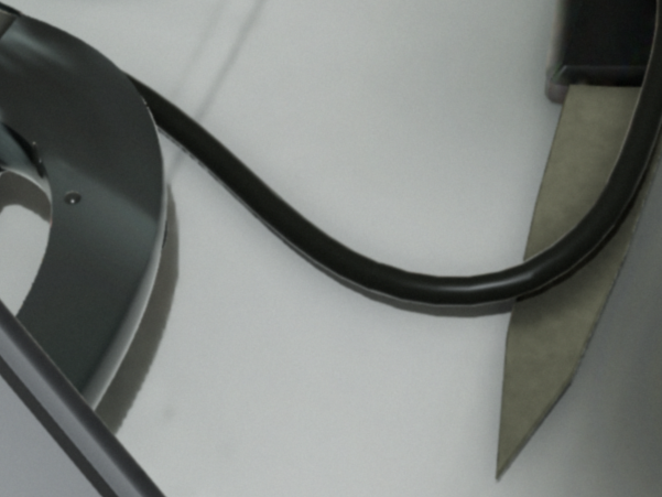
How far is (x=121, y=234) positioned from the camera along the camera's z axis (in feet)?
2.03

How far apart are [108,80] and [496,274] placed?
0.10 metres

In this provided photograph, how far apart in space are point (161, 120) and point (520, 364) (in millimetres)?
115

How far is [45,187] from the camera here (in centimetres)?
63.8

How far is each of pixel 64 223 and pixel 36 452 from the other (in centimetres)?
30.2

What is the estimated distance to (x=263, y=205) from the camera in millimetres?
672

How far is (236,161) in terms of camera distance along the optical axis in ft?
2.23

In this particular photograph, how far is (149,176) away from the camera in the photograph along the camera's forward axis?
630 millimetres

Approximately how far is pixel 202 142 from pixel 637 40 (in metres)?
0.11

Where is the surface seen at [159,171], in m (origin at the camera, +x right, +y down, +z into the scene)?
(-0.039, -0.017, 0.631)

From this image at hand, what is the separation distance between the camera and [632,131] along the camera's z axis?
0.67 metres

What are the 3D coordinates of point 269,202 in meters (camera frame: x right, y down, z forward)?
(-0.015, -0.011, 0.671)

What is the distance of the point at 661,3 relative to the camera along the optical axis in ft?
2.26

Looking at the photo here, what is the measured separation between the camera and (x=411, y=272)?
2.138 ft

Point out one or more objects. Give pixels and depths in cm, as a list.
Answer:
- black power cord [578, 238]: 65.1 cm
